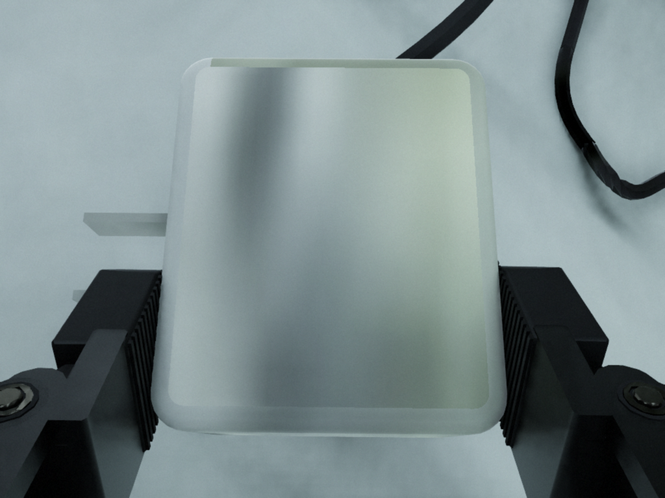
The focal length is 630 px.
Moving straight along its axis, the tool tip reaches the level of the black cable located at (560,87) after 118 mm.
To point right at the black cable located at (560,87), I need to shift 70 mm right and 1 mm up.
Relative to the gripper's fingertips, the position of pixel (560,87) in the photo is higher.
